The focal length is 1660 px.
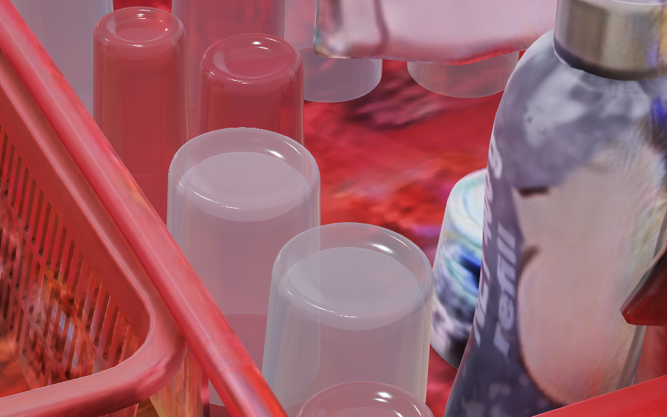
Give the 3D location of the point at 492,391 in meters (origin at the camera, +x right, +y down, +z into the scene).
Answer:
(0.056, 0.065, 0.589)

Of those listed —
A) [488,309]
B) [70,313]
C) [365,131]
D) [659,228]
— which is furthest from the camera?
[365,131]

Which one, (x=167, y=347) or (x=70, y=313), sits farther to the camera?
(x=70, y=313)

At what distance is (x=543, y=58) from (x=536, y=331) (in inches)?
3.75

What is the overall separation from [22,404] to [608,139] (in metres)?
0.20

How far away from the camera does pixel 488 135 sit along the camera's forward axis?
846mm

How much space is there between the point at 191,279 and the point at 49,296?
0.358ft

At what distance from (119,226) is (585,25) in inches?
7.46

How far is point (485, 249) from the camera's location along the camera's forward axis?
581 millimetres

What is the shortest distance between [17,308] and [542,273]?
247mm

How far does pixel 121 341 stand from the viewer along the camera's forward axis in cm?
60.0

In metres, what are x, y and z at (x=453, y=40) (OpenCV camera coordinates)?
(0.055, -0.078, 0.769)

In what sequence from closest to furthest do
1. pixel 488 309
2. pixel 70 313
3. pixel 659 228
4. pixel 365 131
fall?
1. pixel 659 228
2. pixel 488 309
3. pixel 70 313
4. pixel 365 131

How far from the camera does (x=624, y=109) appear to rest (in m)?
0.52

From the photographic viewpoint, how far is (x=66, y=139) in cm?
64.5

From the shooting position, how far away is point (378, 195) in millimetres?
800

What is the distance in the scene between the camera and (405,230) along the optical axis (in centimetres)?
77.8

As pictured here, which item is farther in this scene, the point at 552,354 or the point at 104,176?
the point at 104,176

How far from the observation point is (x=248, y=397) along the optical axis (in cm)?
52.3

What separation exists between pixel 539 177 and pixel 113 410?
158 mm

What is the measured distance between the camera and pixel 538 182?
53.9 centimetres

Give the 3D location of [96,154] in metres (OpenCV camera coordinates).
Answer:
(-0.090, -0.021, 0.629)
